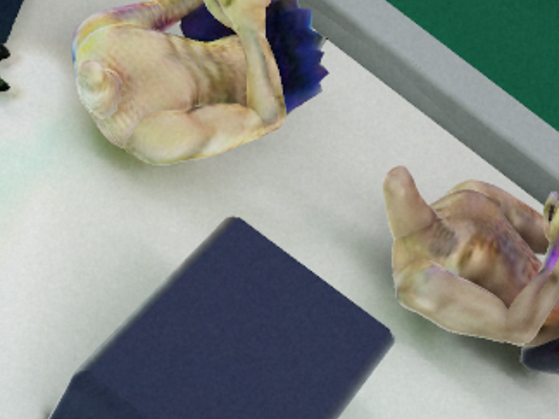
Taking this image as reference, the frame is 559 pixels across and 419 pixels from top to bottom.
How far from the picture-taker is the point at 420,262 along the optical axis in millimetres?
668

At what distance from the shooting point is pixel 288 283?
1.998 feet

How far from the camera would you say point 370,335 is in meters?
0.61

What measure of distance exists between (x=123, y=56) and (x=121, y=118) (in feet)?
0.09

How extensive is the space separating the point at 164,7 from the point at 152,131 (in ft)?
0.23

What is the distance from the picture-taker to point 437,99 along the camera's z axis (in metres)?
0.78

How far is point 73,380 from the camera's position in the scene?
0.54m

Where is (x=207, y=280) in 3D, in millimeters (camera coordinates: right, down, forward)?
(-24, 24, 593)

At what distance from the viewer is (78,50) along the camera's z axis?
68.1 cm

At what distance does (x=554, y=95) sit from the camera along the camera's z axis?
0.83 meters

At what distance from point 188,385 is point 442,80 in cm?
26.7

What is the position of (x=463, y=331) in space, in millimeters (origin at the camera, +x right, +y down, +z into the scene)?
(69, 46, 656)

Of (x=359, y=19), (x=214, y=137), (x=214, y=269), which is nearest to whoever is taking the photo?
(x=214, y=269)

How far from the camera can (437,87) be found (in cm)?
77.4

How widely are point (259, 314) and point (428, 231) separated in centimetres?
11.1

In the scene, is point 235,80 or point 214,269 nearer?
point 214,269

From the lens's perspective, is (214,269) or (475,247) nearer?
(214,269)

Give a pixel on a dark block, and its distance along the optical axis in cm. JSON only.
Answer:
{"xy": [235, 357], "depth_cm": 57.4}
